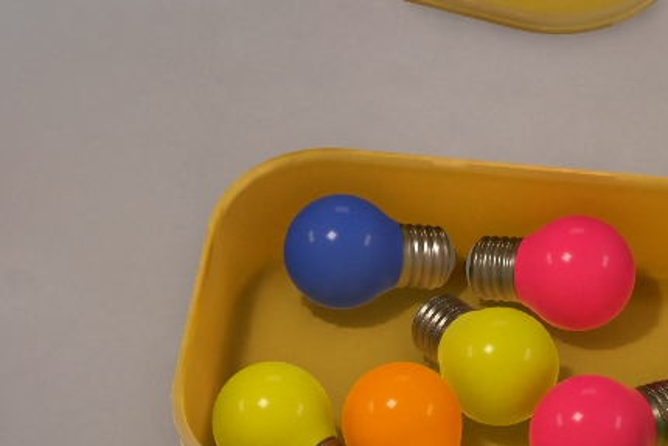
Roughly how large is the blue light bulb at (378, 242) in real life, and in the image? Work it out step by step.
Physical span ≈ 6.3 cm
Edge pixels: (284, 264), (441, 228)
Span in the image = √((441 − 284)² + (264 − 228)²) = 161 px
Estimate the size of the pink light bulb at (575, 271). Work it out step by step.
Physical span ≈ 6.3 cm
Edge pixels: (483, 237), (632, 293)
Span in the image = √((632 − 483)² + (293 − 237)²) = 159 px
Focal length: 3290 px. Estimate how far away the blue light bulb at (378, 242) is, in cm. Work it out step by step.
Distance from the camera = focal length × physical span / span in the image = 3290 × 6.3 / 161 = 128.7 cm
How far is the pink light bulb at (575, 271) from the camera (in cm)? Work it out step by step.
Distance from the camera = focal length × physical span / span in the image = 3290 × 6.3 / 159 = 130.4 cm
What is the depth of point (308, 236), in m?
1.226
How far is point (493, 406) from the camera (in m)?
1.192
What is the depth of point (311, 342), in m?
1.243
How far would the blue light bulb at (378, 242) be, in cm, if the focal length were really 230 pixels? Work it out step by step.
Distance from the camera = focal length × physical span / span in the image = 230 × 6.3 / 161 = 9.0 cm
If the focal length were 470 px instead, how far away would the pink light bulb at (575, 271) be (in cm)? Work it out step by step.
Distance from the camera = focal length × physical span / span in the image = 470 × 6.3 / 159 = 18.6 cm
